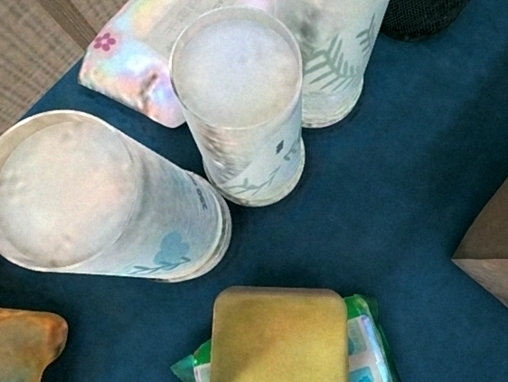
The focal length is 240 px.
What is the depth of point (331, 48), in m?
0.123
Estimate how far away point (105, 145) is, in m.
0.083
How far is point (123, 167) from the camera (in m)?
0.082
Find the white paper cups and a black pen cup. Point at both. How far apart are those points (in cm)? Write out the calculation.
White paper cups: pixel (261, 160), depth ≈ 11.7 cm
Black pen cup: pixel (437, 2), depth ≈ 16.2 cm
Difference in the image plane ≈ 16.8 cm
Depth difference = 16.2 - 11.7 = 4.5 cm
Straight-line distance = √(difference in the image plane² + depth difference²) = √(16.8² + 4.5²) = 17.4 cm
